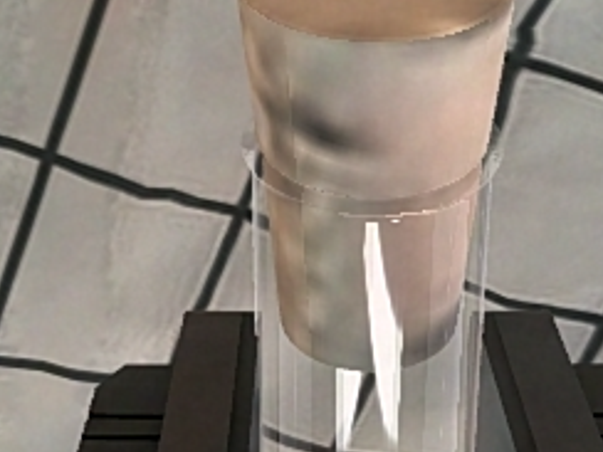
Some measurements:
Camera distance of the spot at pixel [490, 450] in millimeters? 153 mm
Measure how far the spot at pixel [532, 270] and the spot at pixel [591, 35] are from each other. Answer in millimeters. 51 mm
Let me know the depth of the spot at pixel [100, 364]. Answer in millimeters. 378 mm
